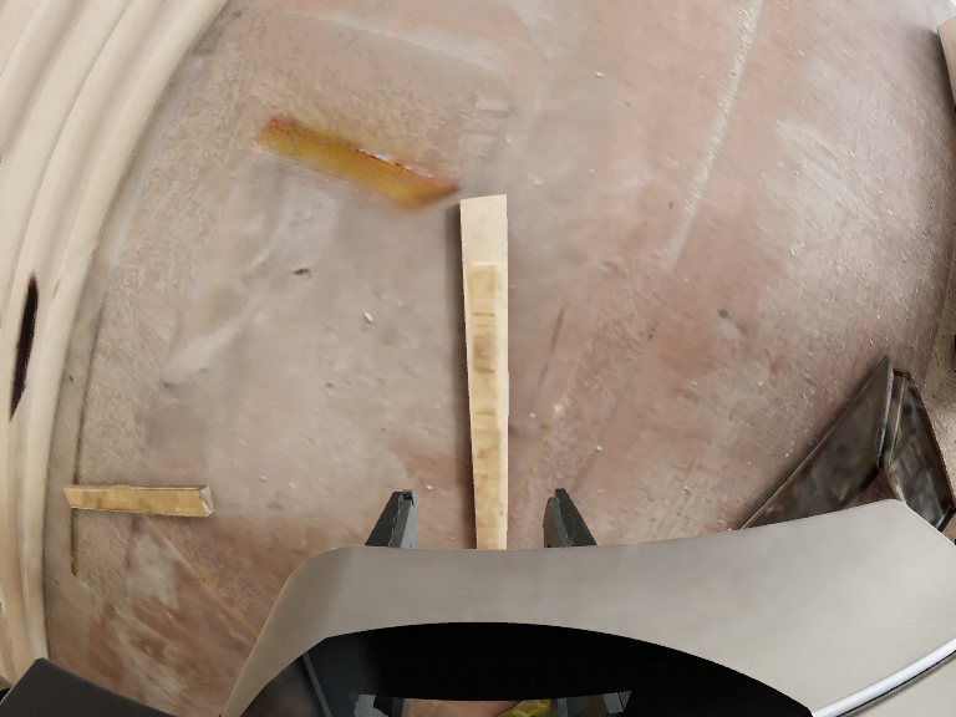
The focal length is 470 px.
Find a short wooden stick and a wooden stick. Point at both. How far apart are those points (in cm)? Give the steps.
Short wooden stick: at (196, 504), depth ≈ 16.7 cm
Wooden stick: at (477, 239), depth ≈ 15.9 cm
Gap across the image ≈ 15.8 cm
Depth gap = 16.7 − 15.9 = 0.8 cm
Total distance = √(gap across the image² + depth gap²) = √(15.8² + 0.8²) = 15.8 cm
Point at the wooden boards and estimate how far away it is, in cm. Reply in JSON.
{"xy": [112, 46], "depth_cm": 12.2}
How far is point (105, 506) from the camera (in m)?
0.168
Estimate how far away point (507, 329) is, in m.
0.162
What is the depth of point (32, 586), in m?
0.169
